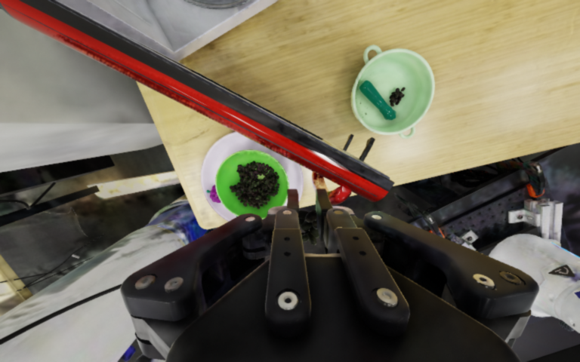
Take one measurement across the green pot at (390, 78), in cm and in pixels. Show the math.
Actual size ≈ 15.7 cm
Opposite edges: (355, 79), (431, 103)
Apparent size = sqrt((431 - 355)^2 + (103 - 79)^2) = 80 px
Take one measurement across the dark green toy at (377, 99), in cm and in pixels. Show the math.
Actual size ≈ 10.4 cm
Opposite edges: (362, 82), (394, 119)
Apparent size = sqrt((394 - 362)^2 + (119 - 82)^2) = 49 px
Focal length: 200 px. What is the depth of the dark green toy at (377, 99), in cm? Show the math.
Depth = focal length * actual size / apparent size = 200 * 10.4 / 49 = 42.4 cm
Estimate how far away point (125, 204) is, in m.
1.453
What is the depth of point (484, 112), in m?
0.454
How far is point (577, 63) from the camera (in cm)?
42.2
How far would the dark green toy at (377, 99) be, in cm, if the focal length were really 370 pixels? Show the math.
Depth = focal length * actual size / apparent size = 370 * 10.4 / 49 = 78.5 cm
